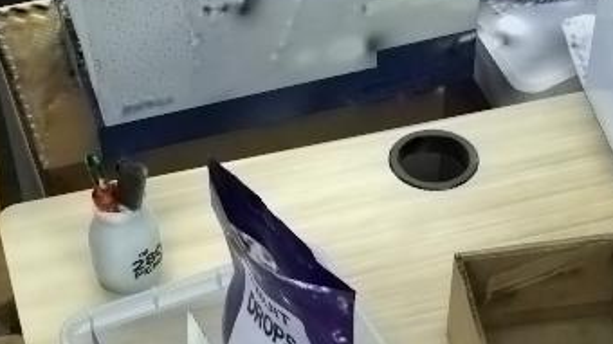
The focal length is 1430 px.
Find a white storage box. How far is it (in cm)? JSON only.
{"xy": [127, 31], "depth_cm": 163.9}
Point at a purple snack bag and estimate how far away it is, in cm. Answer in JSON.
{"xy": [274, 323], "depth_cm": 109.6}
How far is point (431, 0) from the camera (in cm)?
174.4
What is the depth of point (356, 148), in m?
1.502
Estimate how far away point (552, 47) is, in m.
2.124
